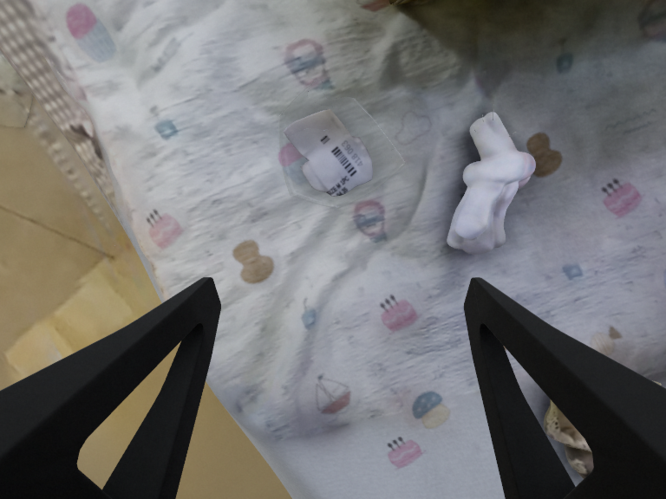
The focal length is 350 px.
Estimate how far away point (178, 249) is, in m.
0.206
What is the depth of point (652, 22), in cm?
21.0
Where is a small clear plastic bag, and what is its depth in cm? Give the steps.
Pixel: (338, 174)
Opposite edges: (288, 104), (364, 196)
Size in pixels = √((364 - 288)² + (196 - 104)²) = 119 px
True size ≈ 6.6 cm
Depth = focal length · true size / size in pixels = 350 · 6.6 / 119 = 19.4 cm
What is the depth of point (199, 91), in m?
0.188
